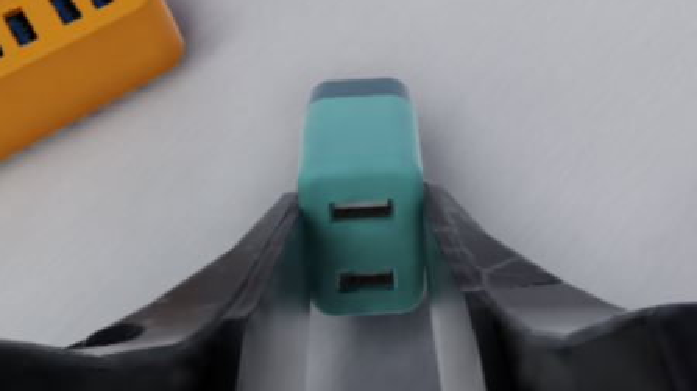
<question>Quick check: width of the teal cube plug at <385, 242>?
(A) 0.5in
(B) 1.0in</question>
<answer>B</answer>
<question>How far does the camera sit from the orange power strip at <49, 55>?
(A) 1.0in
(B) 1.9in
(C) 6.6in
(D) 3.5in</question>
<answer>C</answer>
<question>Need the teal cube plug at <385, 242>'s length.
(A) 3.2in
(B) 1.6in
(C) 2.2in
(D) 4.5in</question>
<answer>C</answer>
